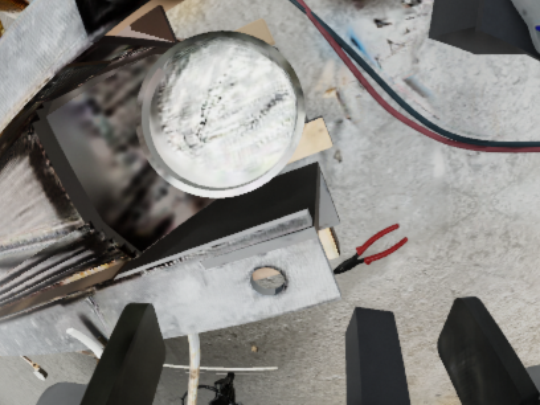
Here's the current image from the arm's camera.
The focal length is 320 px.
Say the depth of point (176, 365).
A. 1988 mm
B. 1059 mm
B.
More than 330 mm between the camera and point (127, 74)?
A. No
B. Yes
A.
Distance of the red handled pliers near (338, 270) from the lens?
A. 1566 mm
B. 766 mm
B.
Find out if point (205, 298) is farther than 300 mm from the camera
A. No
B. Yes
A.
Let me know the depth of point (477, 309).
A. 104 mm
B. 67 mm
B.
Which is closer to where the photo was taken from, point (61, 209) or point (507, 25)?
A. point (507, 25)
B. point (61, 209)
B.
The red handled pliers near (338, 270) and point (176, 365): distance?
A. 754 mm
B. 136 mm
C. 425 mm
D. 240 mm
A.
In this image, is point (309, 11) over 300 mm away from the camera?
A. Yes
B. No
A.
